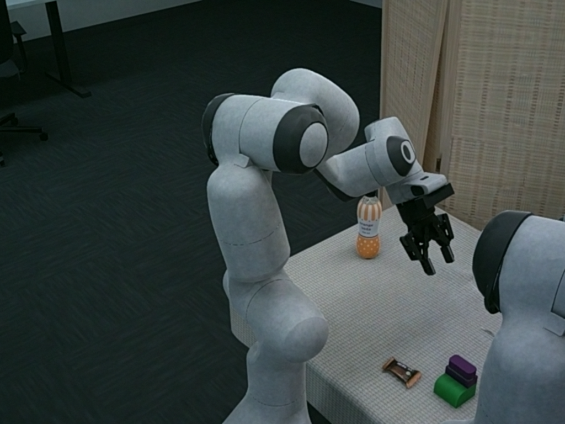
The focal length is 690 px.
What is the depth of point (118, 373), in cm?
258.8
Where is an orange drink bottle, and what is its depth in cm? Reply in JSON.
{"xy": [371, 220], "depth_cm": 185.8}
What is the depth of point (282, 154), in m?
1.016
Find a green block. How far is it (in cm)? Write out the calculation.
Location: (448, 387)
Opposite edges: (434, 385), (471, 397)
Size in pixels = √((471 − 434)² + (397 − 385)²) = 39 px
Real size ≈ 8.0 cm
Distance from the camera = focal length × real size / size in pixels = 690 × 8.0 / 39 = 141.5 cm
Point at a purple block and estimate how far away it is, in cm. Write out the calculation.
Location: (464, 370)
Opposite edges: (448, 361), (477, 382)
Size in pixels = √((477 − 448)² + (382 − 361)²) = 36 px
Real size ≈ 7.2 cm
Distance from the camera = focal length × real size / size in pixels = 690 × 7.2 / 36 = 138.0 cm
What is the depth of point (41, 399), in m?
2.488
